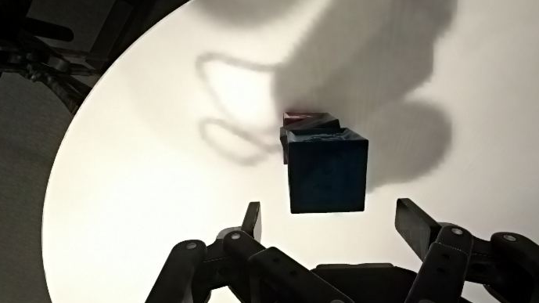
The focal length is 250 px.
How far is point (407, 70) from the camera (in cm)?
30.6
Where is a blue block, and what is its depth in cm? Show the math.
Location: (325, 175)
Edges: (287, 171), (366, 169)
Apparent size = sqrt((366 - 287)^2 + (171 - 169)^2) = 79 px
Physical size ≈ 5.5 cm
Depth = focal length * physical size / apparent size = 250 * 5.5 / 79 = 17.4 cm
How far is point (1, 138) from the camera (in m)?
1.081
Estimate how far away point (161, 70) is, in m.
0.304
